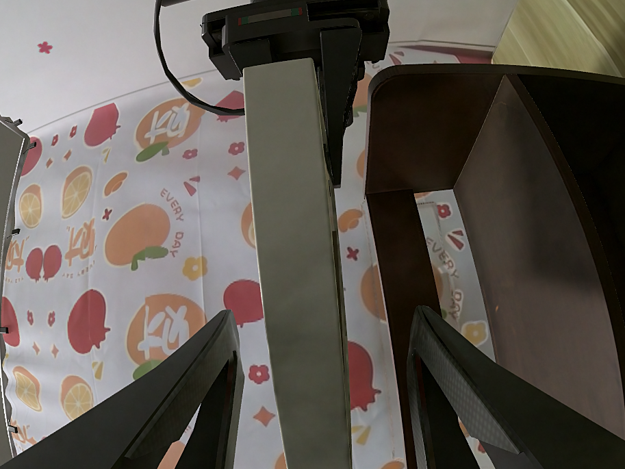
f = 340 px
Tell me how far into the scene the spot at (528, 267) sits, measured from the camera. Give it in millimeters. roughly 258 mm
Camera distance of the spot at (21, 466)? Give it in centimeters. roughly 2.9 cm
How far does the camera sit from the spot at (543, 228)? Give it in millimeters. roughly 230 mm
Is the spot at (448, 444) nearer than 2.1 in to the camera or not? no
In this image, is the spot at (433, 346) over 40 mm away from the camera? yes
